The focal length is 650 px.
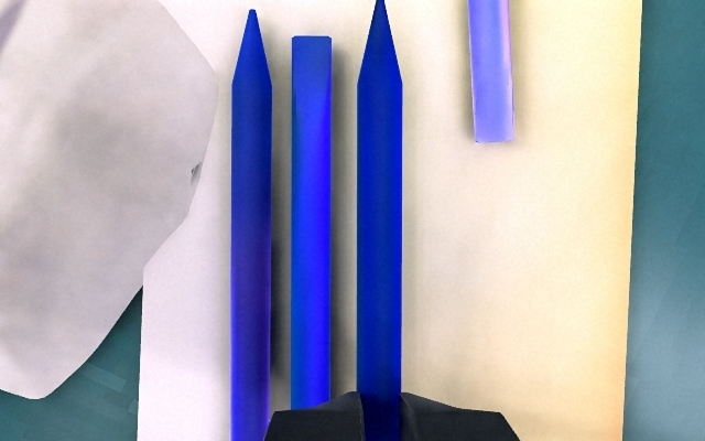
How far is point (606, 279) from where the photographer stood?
0.141 metres

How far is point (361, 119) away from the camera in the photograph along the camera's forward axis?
0.117 metres

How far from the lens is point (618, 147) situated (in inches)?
5.53

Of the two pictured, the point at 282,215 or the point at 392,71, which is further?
the point at 282,215

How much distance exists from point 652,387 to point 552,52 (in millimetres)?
77

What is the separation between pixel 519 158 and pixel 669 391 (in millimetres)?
62

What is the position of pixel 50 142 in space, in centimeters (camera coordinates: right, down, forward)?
(-5.9, -1.5, 12.8)

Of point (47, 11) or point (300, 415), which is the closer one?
point (300, 415)

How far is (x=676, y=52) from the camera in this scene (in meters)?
0.143

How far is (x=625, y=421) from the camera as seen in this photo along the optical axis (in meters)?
0.145

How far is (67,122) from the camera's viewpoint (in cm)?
12.8

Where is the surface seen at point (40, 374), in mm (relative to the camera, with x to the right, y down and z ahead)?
(-67, 33, 141)

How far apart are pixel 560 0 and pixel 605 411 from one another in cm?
8.9

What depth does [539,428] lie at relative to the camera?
142 millimetres

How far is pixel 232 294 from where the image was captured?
135 mm

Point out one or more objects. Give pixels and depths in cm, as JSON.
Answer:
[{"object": "blue stick", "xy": [487, 78], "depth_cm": 13.4}]

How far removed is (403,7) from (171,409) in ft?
0.328

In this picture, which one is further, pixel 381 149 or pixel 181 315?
pixel 181 315
